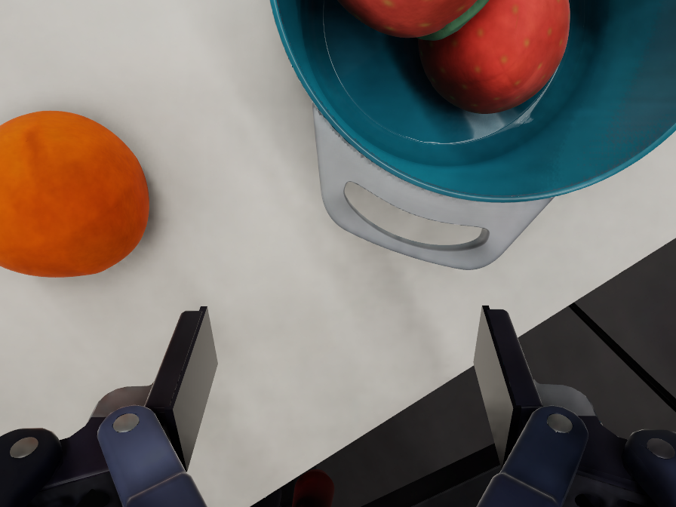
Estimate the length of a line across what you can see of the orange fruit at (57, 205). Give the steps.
Actual size ~ 5.5 cm
Endpoints: (57, 110), (57, 277)
Size in pixels = 277 - 110 = 167 px
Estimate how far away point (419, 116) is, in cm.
21.3
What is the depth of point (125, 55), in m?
0.206
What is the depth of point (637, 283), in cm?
104.7
